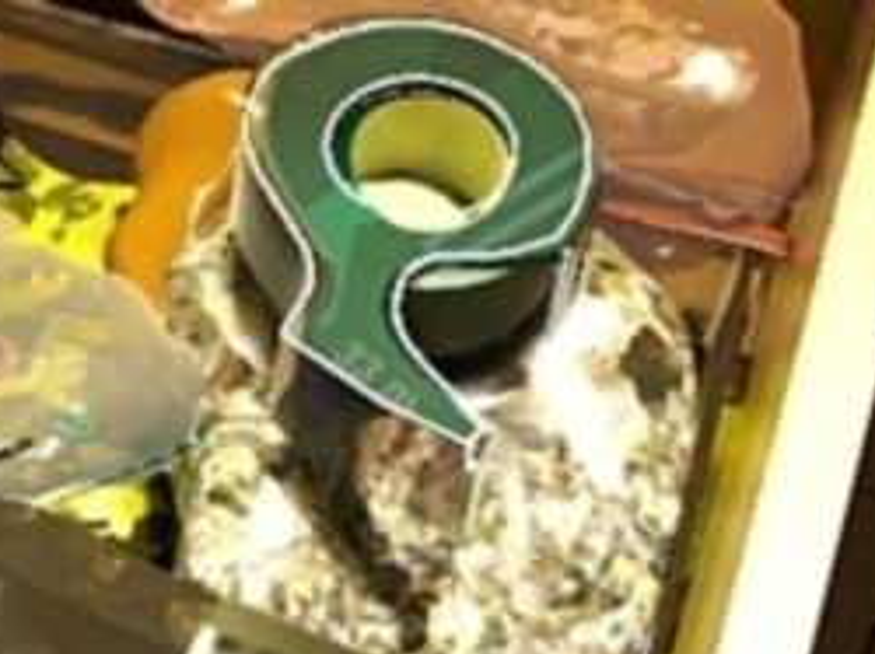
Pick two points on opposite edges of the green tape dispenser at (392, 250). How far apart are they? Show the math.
Actual size ≈ 6.1 cm
Opposite edges: (234, 176), (557, 328)
Size in pixels = √((557 − 234)² + (328 − 176)²) = 357 px
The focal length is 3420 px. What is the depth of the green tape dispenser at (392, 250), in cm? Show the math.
Depth = focal length × actual size / size in pixels = 3420 × 6.1 / 357 = 58.4 cm
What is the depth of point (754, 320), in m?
0.665
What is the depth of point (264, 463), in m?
0.583
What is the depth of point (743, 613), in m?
0.470
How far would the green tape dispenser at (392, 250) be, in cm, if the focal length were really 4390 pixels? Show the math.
Depth = focal length × actual size / size in pixels = 4390 × 6.1 / 357 = 75.0 cm
